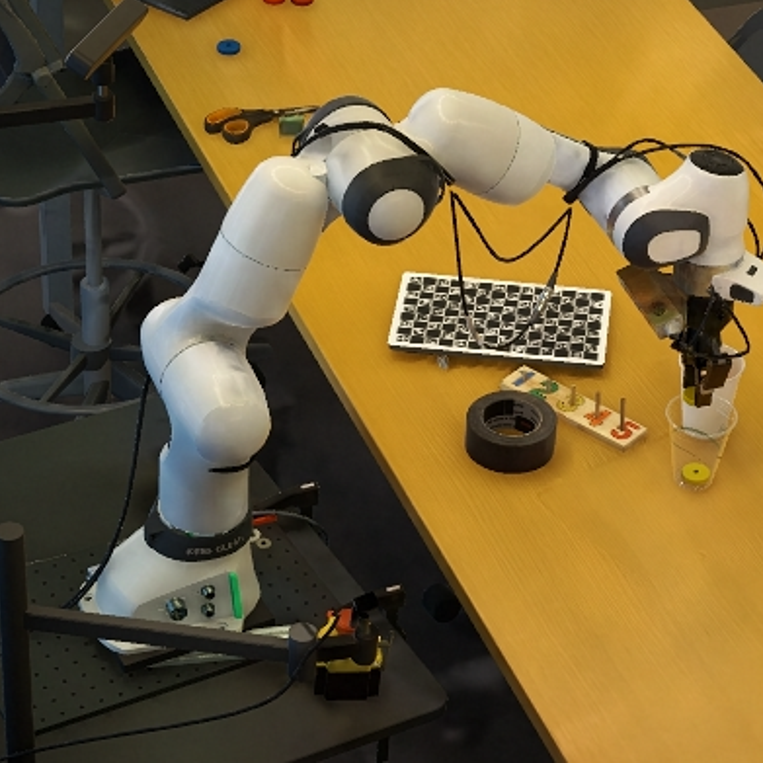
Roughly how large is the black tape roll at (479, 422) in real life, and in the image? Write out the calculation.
Real span ~ 12.1 cm
Edge pixels: (464, 432), (556, 432)
Span in pixels = 556 - 464 = 92 px
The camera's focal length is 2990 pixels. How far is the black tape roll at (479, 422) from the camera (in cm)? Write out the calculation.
Distance = focal length * real span / span in pixels = 2990 * 12.1 / 92 = 393.2 cm
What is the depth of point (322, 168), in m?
3.429
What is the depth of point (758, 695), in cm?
360.1
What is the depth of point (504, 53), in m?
4.814
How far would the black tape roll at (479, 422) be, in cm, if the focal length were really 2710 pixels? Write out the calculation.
Distance = focal length * real span / span in pixels = 2710 * 12.1 / 92 = 356.4 cm
